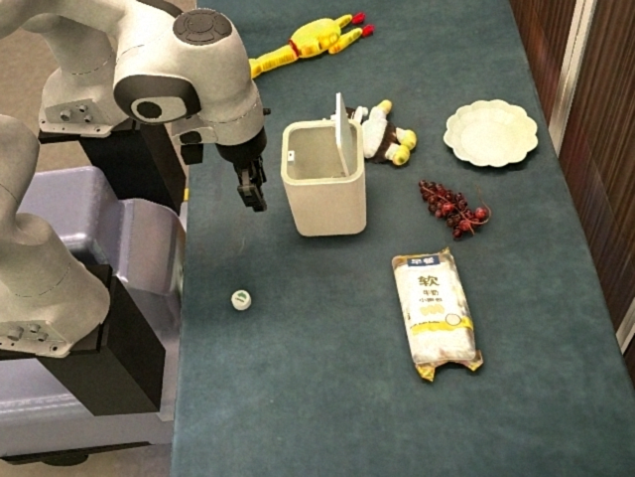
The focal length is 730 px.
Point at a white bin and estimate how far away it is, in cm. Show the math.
Position in the image: (324, 164)
Opposite edges: (320, 120), (325, 235)
Size in the image = √((325 − 320)² + (235 − 120)²) = 115 px
Actual size ≈ 20.6 cm
Distance from the camera = focal length × actual size ÷ size in the image = 730 × 20.6 ÷ 115 = 130.8 cm
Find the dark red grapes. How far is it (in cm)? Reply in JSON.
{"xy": [454, 222], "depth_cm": 130.5}
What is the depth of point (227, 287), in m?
1.299
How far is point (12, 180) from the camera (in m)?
1.014
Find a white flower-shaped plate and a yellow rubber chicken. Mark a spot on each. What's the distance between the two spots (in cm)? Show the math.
White flower-shaped plate: pixel (497, 137), depth ≈ 141.5 cm
Yellow rubber chicken: pixel (320, 36), depth ≈ 156.5 cm
Offset in the image plane ≈ 41.4 cm
Depth offset = 156.5 − 141.5 = 15.0 cm
Distance = √(offset in the image plane² + depth offset²) = √(41.4² + 15.0²) = 44.0 cm
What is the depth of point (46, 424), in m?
1.593
